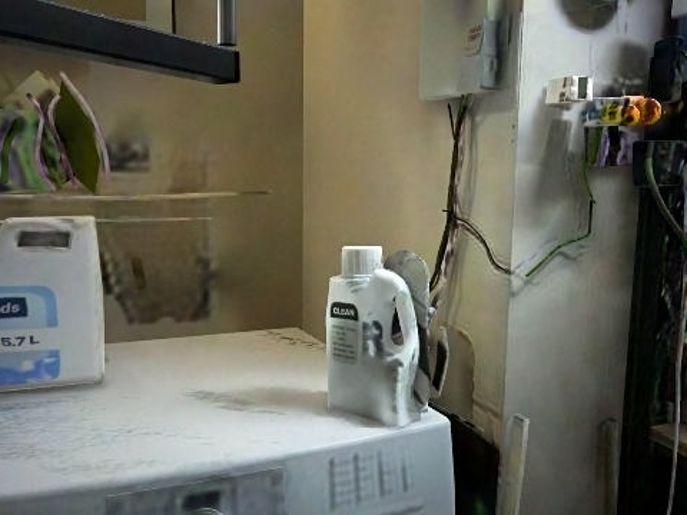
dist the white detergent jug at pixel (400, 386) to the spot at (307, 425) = 13.4 cm
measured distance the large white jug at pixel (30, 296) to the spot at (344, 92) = 77.5 cm
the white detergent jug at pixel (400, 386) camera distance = 89.9 cm
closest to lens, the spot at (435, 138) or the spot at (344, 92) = the spot at (435, 138)
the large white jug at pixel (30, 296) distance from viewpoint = 105.8 cm
